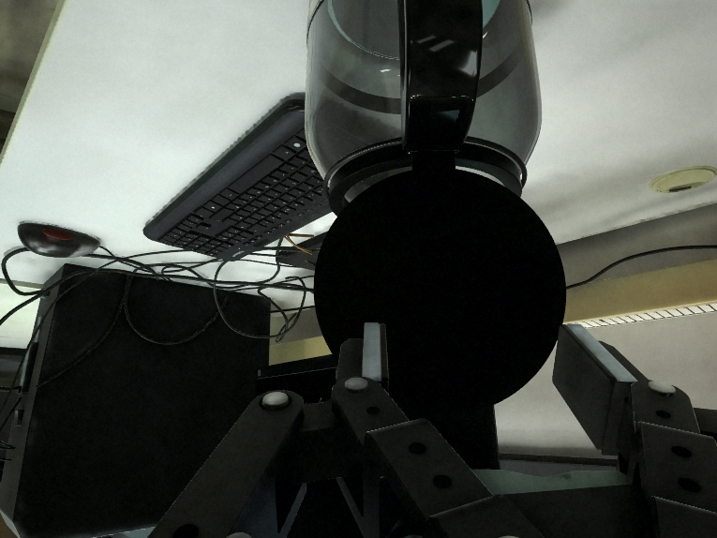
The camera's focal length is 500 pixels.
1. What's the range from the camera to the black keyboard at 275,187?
The depth is 58.6 cm.
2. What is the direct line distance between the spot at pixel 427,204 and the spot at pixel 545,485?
Straight line: 16.4 cm.
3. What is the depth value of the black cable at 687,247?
I'd say 62.2 cm.
